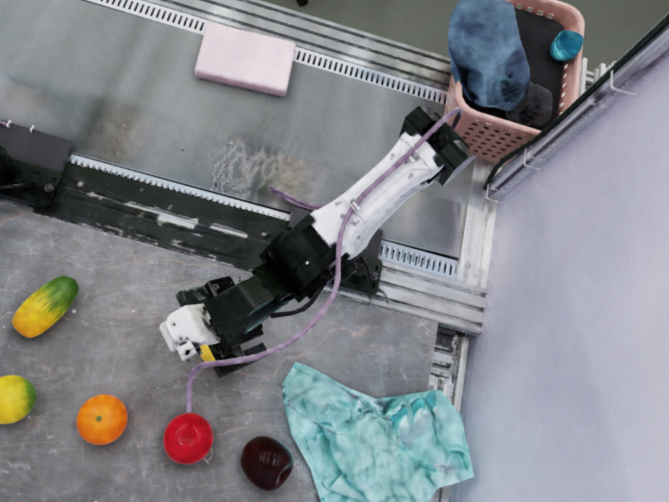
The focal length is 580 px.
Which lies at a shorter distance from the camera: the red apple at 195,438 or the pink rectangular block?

red apple

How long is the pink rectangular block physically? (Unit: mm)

189

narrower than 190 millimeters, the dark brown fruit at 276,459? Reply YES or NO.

YES

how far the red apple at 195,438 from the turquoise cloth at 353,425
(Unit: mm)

258

